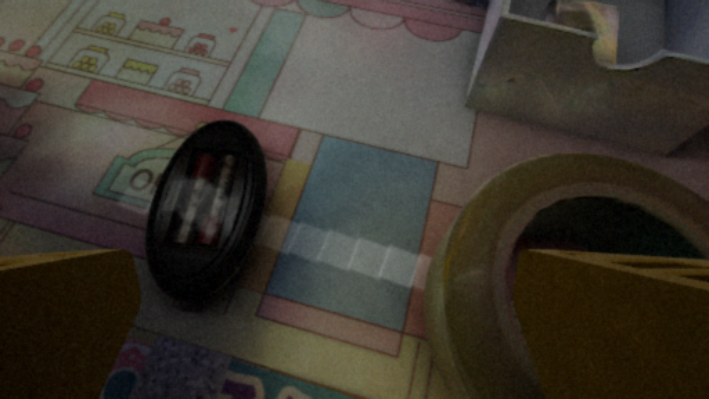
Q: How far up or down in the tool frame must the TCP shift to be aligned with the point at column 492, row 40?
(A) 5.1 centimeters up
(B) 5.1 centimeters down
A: A
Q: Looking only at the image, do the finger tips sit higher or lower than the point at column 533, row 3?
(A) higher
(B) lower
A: B
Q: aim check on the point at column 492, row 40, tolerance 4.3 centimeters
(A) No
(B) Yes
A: A
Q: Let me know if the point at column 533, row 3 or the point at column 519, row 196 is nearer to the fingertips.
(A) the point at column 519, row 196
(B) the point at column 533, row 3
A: A
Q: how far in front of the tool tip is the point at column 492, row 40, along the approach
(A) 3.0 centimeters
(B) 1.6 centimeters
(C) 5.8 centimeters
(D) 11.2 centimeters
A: D
